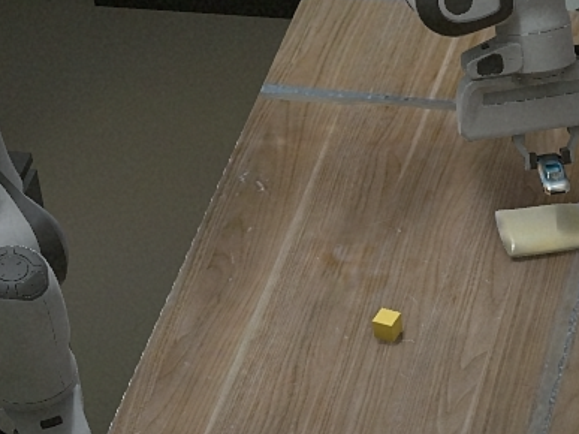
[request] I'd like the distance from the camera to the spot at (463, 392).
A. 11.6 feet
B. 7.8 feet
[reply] A
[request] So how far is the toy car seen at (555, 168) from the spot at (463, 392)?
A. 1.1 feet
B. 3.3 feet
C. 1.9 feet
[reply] A
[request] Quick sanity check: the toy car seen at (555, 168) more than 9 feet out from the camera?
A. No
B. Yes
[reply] B
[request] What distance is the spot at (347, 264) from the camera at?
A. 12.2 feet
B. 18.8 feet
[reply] A
